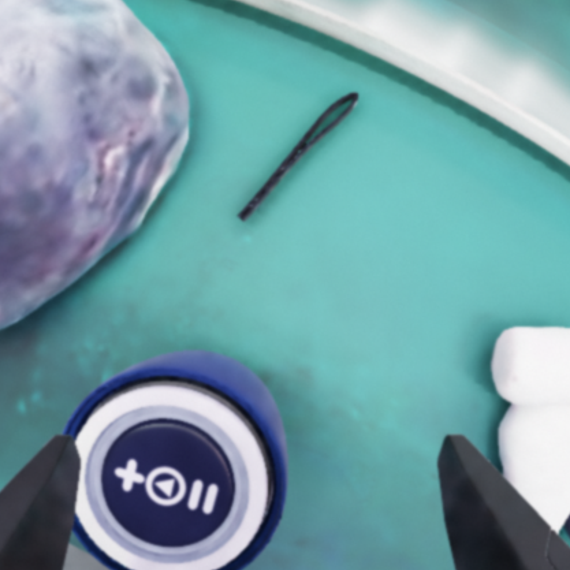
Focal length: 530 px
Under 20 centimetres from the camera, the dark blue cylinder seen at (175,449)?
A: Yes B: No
A
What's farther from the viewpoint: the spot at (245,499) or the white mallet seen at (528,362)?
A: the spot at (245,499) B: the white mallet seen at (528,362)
B
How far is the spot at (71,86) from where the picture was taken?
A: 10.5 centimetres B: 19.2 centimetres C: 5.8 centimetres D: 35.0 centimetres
B
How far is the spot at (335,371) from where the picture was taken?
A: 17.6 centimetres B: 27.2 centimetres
B
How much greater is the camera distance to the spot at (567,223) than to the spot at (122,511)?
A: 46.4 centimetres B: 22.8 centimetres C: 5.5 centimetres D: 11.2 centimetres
D
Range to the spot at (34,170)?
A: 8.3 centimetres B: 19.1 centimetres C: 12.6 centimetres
B
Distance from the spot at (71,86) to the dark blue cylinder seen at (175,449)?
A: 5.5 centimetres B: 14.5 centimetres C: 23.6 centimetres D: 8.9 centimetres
B
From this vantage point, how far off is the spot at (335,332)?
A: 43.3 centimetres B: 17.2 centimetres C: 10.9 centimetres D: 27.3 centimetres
D
